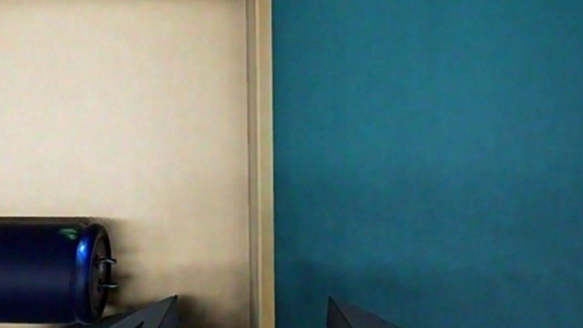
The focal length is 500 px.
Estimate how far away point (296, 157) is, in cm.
20.0
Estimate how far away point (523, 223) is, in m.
0.200
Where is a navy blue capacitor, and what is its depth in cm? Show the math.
Pixel: (52, 255)
Opposite edges: (8, 322), (9, 221)
Size in the image = sqrt((9 - 8)**2 + (322 - 221)**2) = 101 px
Physical size ~ 3.4 cm
Distance from the camera = focal length * physical size / size in the image = 500 * 3.4 / 101 = 16.8 cm
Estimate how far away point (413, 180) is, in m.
0.200
